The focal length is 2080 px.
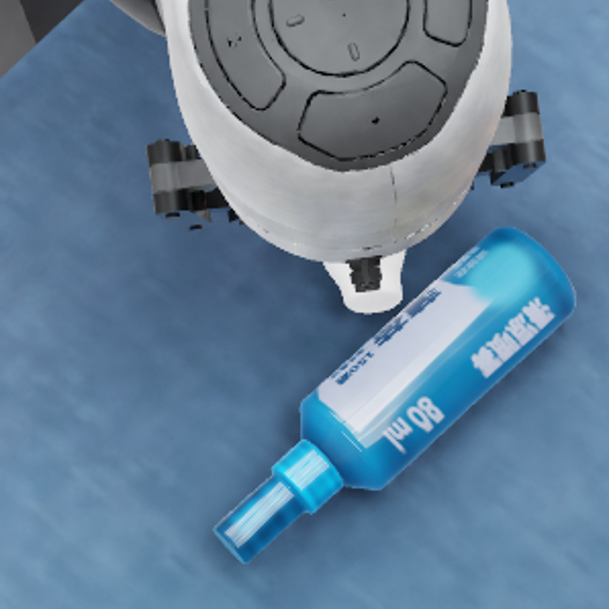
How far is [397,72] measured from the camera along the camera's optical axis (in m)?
0.477

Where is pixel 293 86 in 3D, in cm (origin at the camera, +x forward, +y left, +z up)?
(47.7, 0.3, 5.0)

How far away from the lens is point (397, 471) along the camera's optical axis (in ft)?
2.503

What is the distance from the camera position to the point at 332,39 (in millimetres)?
477

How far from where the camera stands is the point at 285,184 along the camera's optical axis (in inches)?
19.63

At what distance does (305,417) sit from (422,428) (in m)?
0.043

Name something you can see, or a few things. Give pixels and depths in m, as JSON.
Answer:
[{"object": "blue spray bottle", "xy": [368, 391], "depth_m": 0.755}]

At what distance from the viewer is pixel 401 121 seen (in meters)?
0.481

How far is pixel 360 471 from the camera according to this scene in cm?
75.5

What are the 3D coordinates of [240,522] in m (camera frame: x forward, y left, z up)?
(0.752, 0.023, -0.079)

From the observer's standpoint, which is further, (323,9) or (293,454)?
(293,454)

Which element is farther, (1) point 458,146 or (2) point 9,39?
(2) point 9,39

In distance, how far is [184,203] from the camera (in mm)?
718

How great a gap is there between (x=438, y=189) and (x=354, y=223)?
0.078 ft

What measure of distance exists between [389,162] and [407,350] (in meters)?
0.276

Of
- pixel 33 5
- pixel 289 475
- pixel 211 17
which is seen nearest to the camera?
pixel 211 17

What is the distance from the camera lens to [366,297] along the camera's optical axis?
792mm
